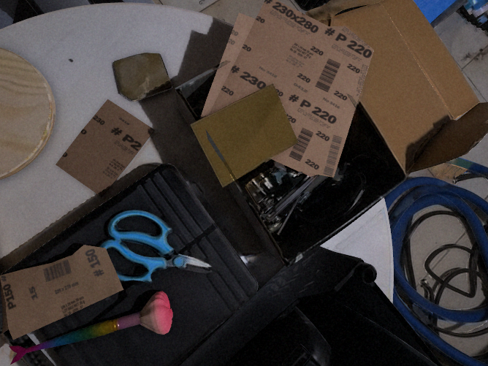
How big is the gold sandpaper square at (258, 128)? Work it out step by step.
Real span ≈ 12.9 cm
Opposite edges: (206, 156), (287, 114)
Span in the image = √((287 - 206)² + (156 - 114)²) = 91 px
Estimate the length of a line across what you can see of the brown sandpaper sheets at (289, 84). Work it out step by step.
Real span ≈ 18.7 cm
Opposite edges: (236, 60), (354, 113)
Span in the image = √((354 - 236)² + (113 - 60)²) = 129 px
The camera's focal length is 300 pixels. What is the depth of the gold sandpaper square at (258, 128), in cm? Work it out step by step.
Depth = focal length · real span / span in the image = 300 · 12.9 / 91 = 42.5 cm
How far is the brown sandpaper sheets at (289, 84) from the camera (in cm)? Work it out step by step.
Depth = focal length · real span / span in the image = 300 · 18.7 / 129 = 43.5 cm
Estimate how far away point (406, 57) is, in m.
0.537
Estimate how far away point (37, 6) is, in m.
0.717
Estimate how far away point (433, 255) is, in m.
1.253
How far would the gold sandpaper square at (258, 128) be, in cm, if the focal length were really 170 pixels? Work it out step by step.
Depth = focal length · real span / span in the image = 170 · 12.9 / 91 = 24.1 cm
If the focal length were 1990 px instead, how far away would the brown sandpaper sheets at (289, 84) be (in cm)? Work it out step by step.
Depth = focal length · real span / span in the image = 1990 · 18.7 / 129 = 288.5 cm
